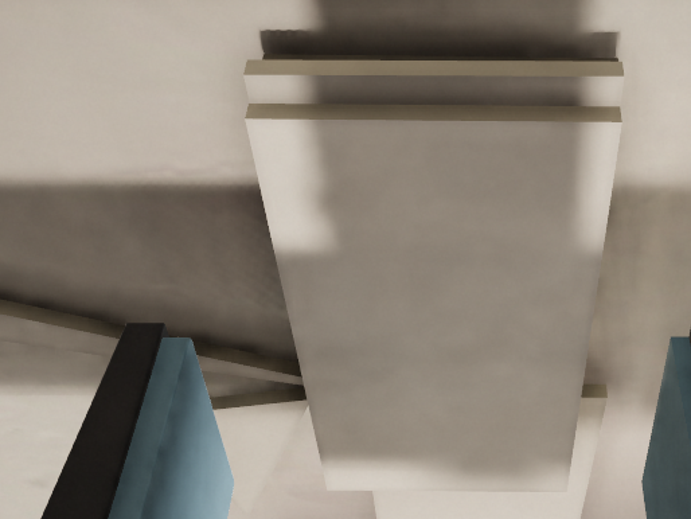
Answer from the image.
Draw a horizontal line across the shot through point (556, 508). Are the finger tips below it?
no

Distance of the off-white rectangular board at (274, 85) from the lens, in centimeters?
9.6

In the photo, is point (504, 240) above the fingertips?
yes

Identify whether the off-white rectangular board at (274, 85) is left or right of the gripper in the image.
left

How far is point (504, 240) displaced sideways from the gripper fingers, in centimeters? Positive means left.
-0.8

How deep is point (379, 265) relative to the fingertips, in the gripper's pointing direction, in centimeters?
0.6

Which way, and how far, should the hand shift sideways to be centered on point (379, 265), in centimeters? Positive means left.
0.5

